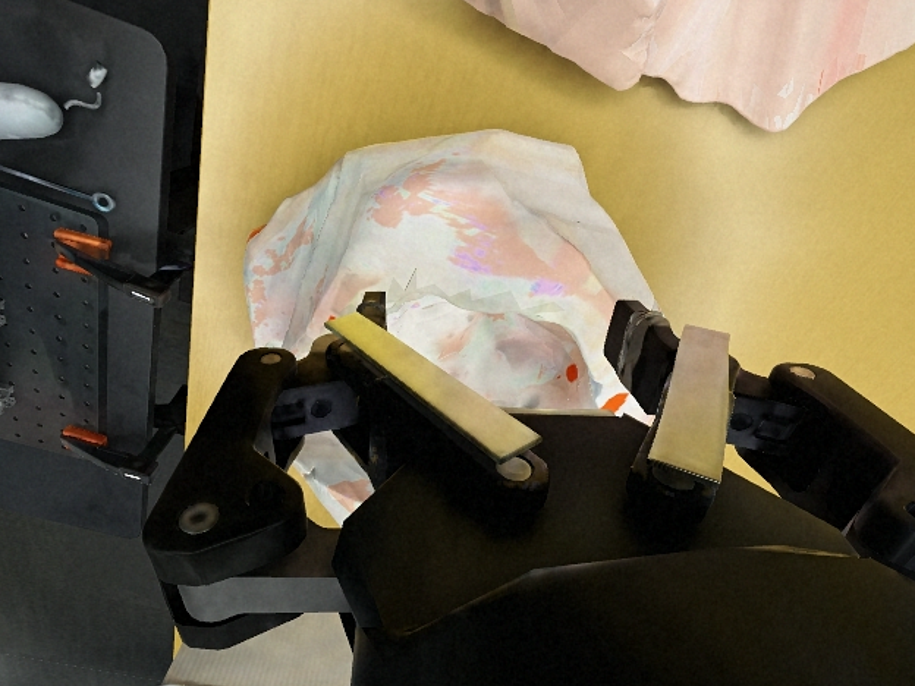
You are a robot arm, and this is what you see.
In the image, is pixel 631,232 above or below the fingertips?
above
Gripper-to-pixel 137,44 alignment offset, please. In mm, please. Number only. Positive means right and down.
[-236, -96]
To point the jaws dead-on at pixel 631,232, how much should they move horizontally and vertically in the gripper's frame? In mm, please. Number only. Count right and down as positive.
[147, 33]
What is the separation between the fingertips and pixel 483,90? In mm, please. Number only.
238
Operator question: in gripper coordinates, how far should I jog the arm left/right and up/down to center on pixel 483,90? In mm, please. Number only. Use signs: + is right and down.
[19, -67]
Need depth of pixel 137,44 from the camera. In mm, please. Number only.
344
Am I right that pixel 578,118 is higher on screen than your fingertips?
yes
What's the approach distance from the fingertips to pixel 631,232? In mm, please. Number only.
224
